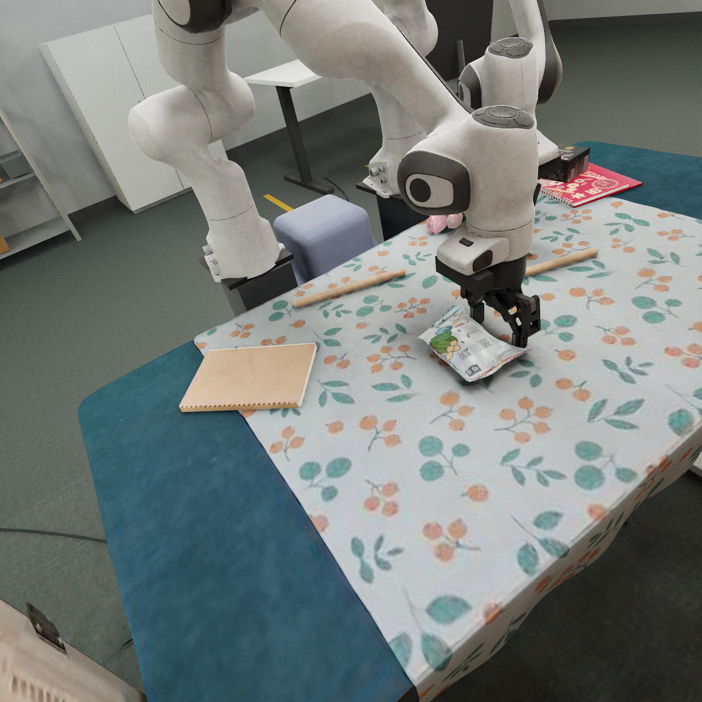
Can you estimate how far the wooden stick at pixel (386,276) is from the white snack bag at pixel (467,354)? 0.309 meters
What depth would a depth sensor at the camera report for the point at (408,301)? 0.912 meters
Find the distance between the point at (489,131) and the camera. 0.553 meters
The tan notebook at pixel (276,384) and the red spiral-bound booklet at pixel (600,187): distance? 0.841 meters
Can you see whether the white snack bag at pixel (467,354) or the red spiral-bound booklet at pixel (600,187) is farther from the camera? The red spiral-bound booklet
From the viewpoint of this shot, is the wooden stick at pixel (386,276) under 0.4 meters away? No
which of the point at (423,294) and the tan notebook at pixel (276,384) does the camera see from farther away The point at (423,294)
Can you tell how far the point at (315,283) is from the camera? 1.033 meters
